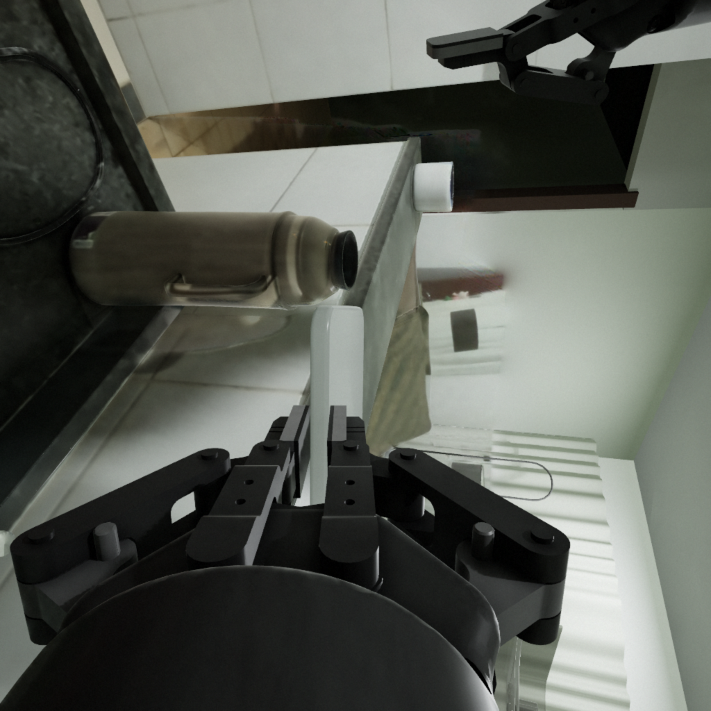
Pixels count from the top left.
Let me know the depth of the black power cord at 89,197. Answer in millimetres.
Answer:
509 millimeters
Measure the straight-line distance from the white cup at 437,186 to the beige thermos flask at 262,252. Answer in millimetres.
Answer:
455 millimeters
Work out which of the beige thermos flask at 262,252 and the white cup at 437,186 is closer to the camera.
Answer:
the beige thermos flask
Which one is more distant from the lens: point 259,687 or point 391,505?
Answer:
point 391,505
Could you estimate how far point 23,569 is from the camera in millimetres?
Answer:
101 millimeters
If you stretched a string from point 398,212 straight to the black power cord at 89,197, how long would it be in millimetres?
Answer:
406 millimeters
